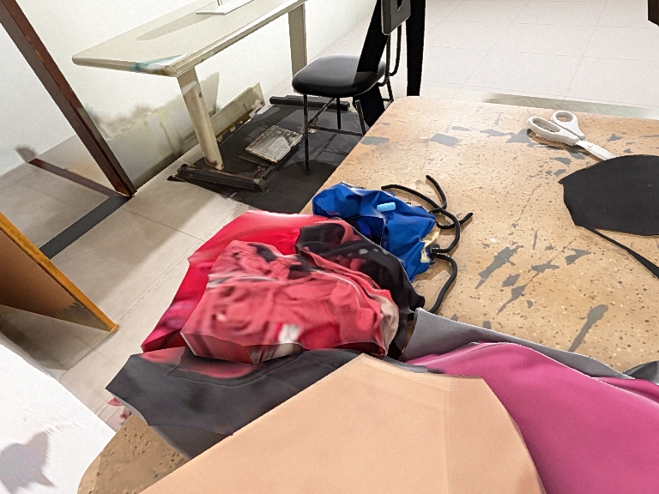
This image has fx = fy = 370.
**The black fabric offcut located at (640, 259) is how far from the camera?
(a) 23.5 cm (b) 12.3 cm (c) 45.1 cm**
(c) 45.1 cm

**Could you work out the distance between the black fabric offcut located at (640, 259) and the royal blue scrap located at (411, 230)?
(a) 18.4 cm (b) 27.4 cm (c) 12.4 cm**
(b) 27.4 cm

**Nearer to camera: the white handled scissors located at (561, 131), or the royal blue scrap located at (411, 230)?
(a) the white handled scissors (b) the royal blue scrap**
(b) the royal blue scrap

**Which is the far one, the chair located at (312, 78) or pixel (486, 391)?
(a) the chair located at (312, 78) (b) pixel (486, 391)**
(a) the chair located at (312, 78)

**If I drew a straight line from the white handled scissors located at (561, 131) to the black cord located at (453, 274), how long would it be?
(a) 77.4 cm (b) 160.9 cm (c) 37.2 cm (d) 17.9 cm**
(c) 37.2 cm

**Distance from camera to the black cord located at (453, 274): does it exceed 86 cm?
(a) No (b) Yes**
(a) No

